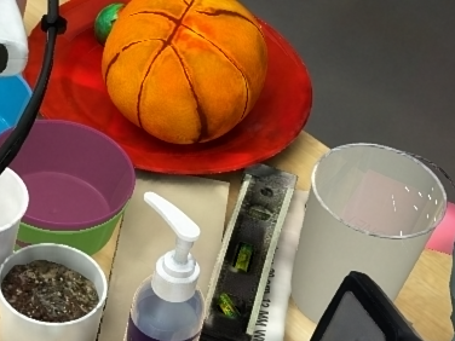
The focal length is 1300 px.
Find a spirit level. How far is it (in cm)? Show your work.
Pixel: (226, 292)
Endpoints: (217, 257), (268, 272)
Size in the image = sqrt((268 - 217)**2 + (272 - 257)**2) = 53 px
Real size ~ 4.2 cm
Depth = focal length * real size / size in the image = 1300 * 4.2 / 53 = 103.0 cm
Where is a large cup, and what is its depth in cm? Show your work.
Pixel: (381, 227)
Endpoints: (301, 225), (423, 249)
Size in the image = sqrt((423 - 301)**2 + (249 - 225)**2) = 124 px
Real size ~ 9.0 cm
Depth = focal length * real size / size in the image = 1300 * 9.0 / 124 = 94.4 cm
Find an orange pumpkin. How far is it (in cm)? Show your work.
Pixel: (167, 69)
Endpoints: (101, 71), (265, 71)
Size in the image = 265 - 101 = 164 px
Real size ~ 13.7 cm
Depth = focal length * real size / size in the image = 1300 * 13.7 / 164 = 108.6 cm
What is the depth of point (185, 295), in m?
0.789
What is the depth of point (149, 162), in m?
1.079
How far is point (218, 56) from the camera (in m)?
1.052
